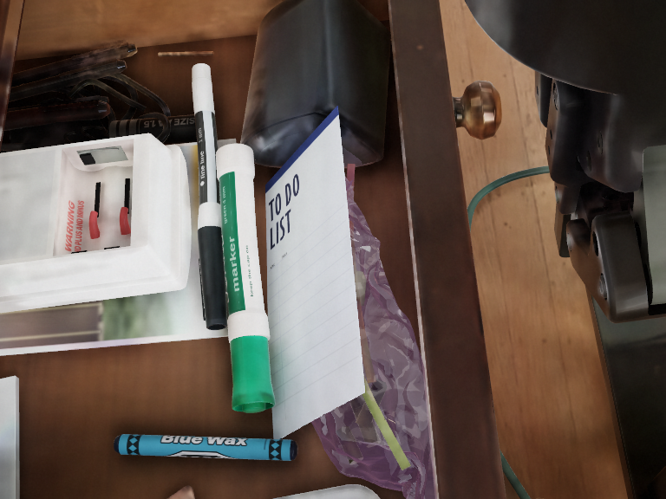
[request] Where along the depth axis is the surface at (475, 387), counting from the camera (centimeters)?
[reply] 26.5 centimetres
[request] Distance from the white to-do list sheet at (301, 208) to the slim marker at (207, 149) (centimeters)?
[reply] 6.0 centimetres
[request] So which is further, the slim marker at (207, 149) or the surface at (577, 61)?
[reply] The slim marker at (207, 149)
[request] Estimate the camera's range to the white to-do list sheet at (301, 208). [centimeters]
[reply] 35.9 centimetres
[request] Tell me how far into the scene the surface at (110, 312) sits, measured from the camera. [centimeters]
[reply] 37.0 centimetres
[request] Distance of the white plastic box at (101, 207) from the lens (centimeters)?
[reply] 36.6 centimetres
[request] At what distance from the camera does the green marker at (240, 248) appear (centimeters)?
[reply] 35.9 centimetres
